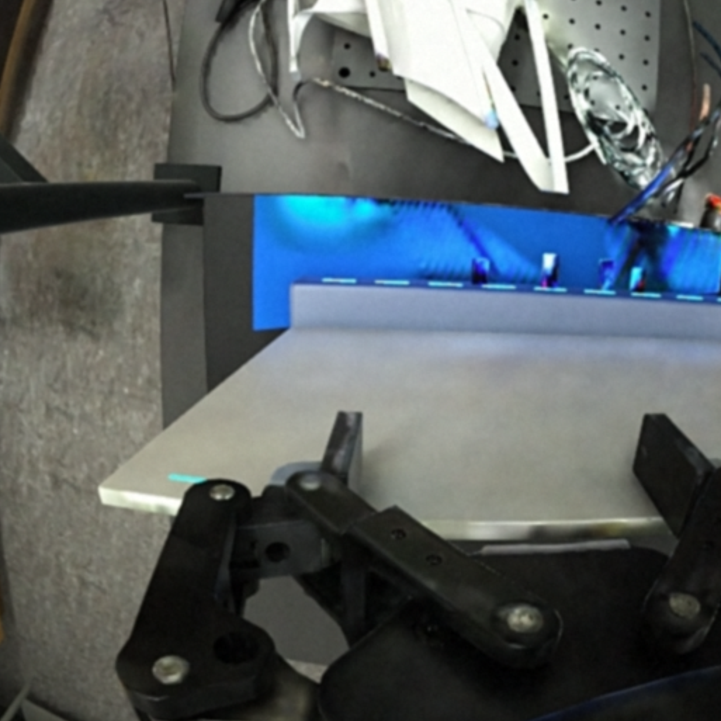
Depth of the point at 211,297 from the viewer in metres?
0.44 m.
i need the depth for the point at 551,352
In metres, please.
0.33 m.
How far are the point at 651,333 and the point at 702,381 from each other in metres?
0.12 m.
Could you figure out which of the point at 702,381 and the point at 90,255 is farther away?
The point at 90,255.
